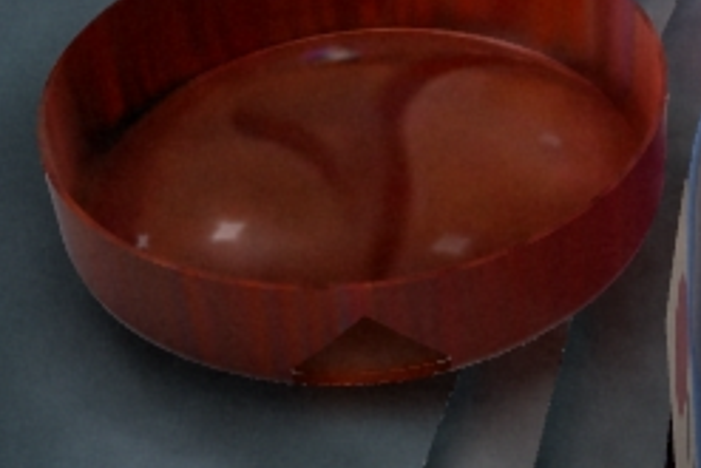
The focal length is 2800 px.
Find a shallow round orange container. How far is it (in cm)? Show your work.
Position in the image: (393, 97)
Opposite edges: (39, 151), (666, 151)
Size in the image = 666 - 39 = 627 px
True size ≈ 12.3 cm
Distance = focal length × true size / size in the image = 2800 × 12.3 / 627 = 54.9 cm
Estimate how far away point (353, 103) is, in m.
0.551
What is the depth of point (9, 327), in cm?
51.8
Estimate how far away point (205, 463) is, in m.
0.484
